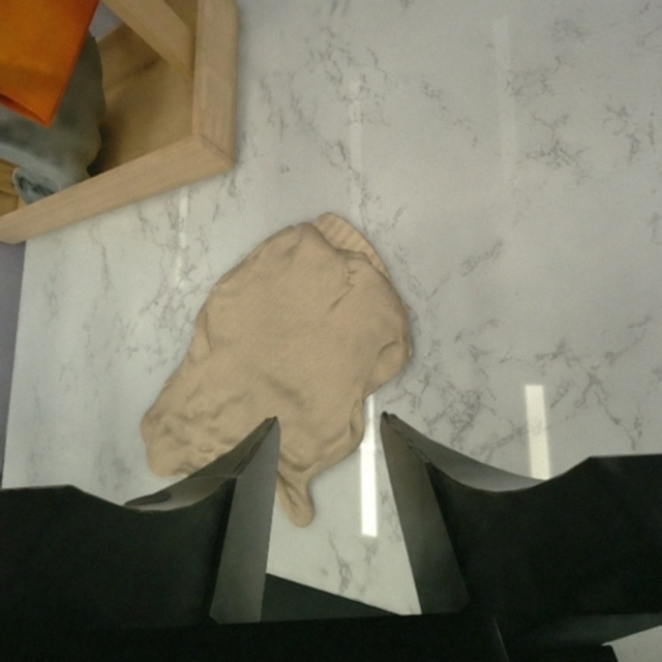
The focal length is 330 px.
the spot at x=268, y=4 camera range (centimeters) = 42.3
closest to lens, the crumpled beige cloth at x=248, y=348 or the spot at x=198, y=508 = spot at x=198, y=508
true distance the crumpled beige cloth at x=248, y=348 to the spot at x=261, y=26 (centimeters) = 40.8
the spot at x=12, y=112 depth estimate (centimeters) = 37.1
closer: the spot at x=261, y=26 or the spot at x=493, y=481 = spot at x=493, y=481
